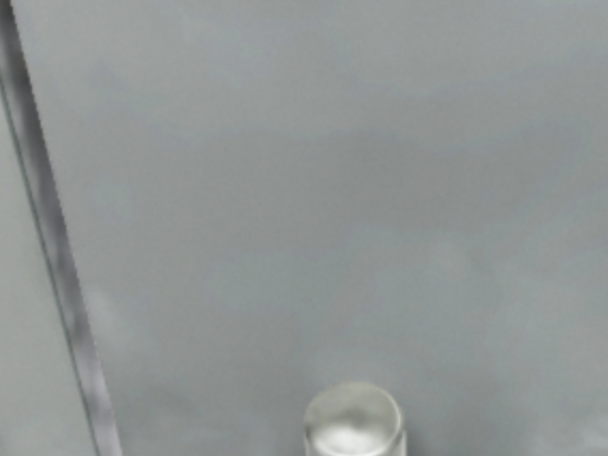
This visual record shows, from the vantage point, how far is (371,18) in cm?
16.9

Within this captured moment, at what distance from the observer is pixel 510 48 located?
17.1cm

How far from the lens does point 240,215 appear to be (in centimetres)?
19.4

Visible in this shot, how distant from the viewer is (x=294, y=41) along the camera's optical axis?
0.563 feet

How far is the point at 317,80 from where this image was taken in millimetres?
176

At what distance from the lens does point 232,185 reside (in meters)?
0.190

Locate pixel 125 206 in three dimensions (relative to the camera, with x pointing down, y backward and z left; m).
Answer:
(-0.003, -0.193, 0.023)

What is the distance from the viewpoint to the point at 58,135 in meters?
0.184

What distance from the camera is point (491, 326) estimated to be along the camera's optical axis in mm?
209

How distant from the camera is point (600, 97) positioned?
0.579 ft

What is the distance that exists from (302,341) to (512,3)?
0.216ft

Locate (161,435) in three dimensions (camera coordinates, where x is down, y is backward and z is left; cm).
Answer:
(3.2, -23.2, 2.2)

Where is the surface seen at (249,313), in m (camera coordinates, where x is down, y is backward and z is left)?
(0.012, -0.209, 0.007)
